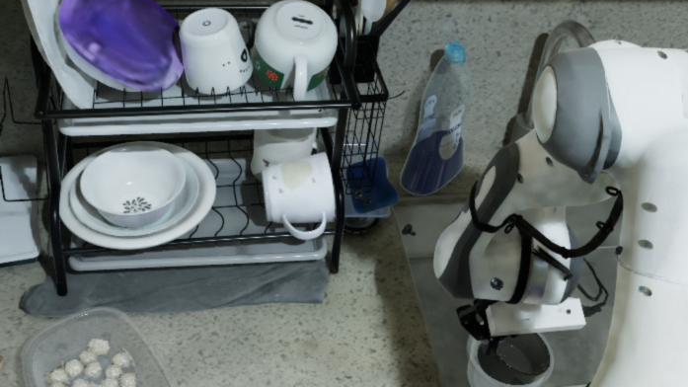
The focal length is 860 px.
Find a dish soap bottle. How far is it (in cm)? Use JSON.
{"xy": [426, 167], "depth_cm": 146.9}
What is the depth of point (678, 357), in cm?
64.0
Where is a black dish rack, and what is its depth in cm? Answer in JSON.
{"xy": [362, 52], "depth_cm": 133.6}
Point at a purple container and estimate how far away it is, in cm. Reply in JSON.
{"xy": [148, 50], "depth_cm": 114.2}
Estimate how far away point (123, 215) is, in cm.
120.1
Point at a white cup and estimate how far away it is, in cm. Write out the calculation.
Location: (202, 42)
Opposite edges: (181, 48), (248, 54)
Apparent span = sqrt((248 - 181)^2 + (54 - 48)^2) = 67 px
Physical span: about 9.1 cm
Distance = focal length * physical span / apparent span = 860 * 9.1 / 67 = 116.8 cm
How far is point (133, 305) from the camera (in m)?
1.236
